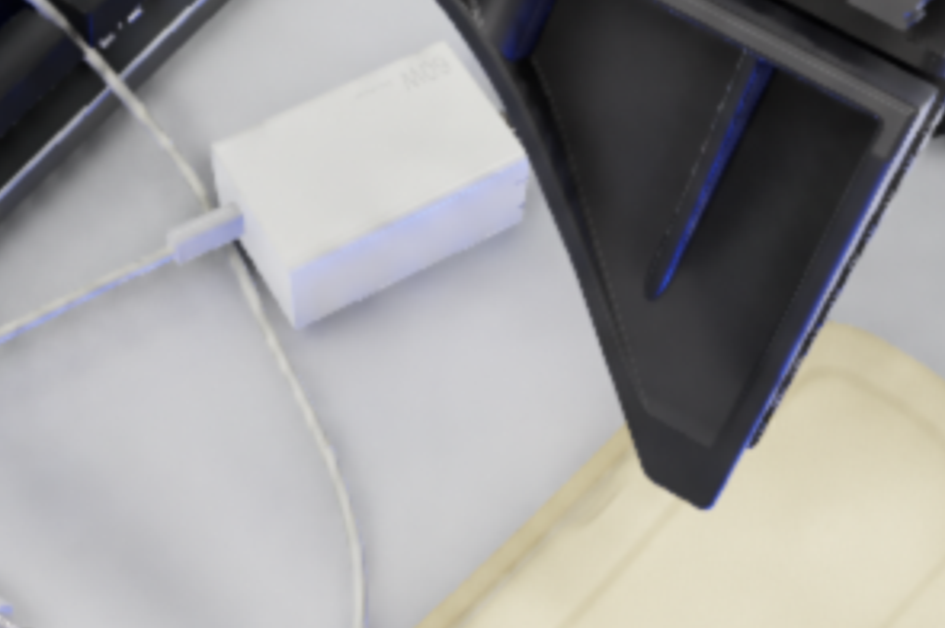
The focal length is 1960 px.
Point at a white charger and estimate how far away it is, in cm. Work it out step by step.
Location: (321, 245)
Endpoints: (301, 104), (388, 284)
Span in the image = sqrt((388 - 301)^2 + (284 - 104)^2) = 200 px
Physical span ≈ 4.9 cm
Distance from the camera = focal length * physical span / span in the image = 1960 * 4.9 / 200 = 48.0 cm
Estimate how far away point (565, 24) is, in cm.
29.8
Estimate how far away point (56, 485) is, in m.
0.460
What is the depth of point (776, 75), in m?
0.288
